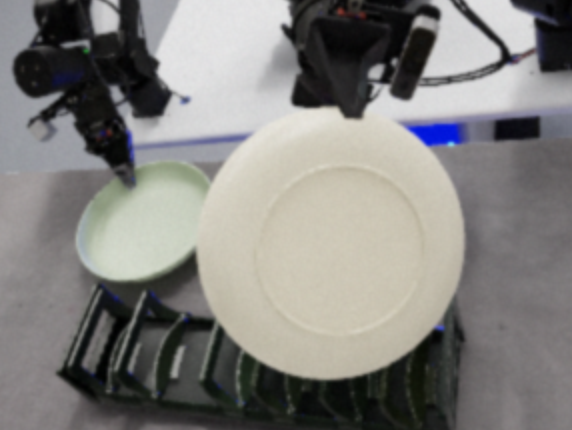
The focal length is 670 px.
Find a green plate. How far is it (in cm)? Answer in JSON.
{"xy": [117, 249], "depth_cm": 87.7}
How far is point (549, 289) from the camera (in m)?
0.642
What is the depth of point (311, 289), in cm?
45.7
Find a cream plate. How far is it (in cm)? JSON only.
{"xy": [369, 219], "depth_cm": 45.5}
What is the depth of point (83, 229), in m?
0.895
